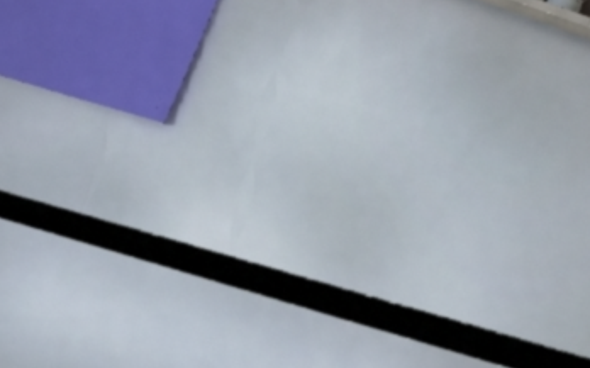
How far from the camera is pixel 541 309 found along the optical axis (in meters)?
0.516

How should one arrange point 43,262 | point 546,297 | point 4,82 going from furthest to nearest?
point 4,82, point 43,262, point 546,297

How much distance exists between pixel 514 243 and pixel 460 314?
0.056 meters

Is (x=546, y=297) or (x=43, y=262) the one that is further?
(x=43, y=262)

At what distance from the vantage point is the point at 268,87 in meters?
0.607

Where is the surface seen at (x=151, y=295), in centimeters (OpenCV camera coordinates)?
(-9.6, 7.6, 59.7)

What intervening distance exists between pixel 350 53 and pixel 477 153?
11.6 centimetres

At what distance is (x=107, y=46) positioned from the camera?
65.2 centimetres

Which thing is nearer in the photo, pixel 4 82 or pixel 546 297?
pixel 546 297

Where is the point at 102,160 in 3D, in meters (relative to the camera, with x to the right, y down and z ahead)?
(-0.137, -0.017, 0.633)

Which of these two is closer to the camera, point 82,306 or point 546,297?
point 546,297

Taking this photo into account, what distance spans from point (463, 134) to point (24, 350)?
33.5 cm

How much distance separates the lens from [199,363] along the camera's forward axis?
0.575 meters

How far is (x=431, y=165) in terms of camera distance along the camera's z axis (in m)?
0.558

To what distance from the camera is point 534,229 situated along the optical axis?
0.528m

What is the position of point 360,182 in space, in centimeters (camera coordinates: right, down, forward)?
(4.4, -0.1, 57.0)

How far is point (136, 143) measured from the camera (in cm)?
62.8

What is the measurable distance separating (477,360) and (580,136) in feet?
0.514

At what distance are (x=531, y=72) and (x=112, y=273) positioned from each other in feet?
1.040

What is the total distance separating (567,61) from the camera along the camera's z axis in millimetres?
546

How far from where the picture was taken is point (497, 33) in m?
0.565

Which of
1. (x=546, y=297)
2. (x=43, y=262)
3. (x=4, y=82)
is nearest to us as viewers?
(x=546, y=297)

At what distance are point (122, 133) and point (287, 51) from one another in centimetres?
13.3
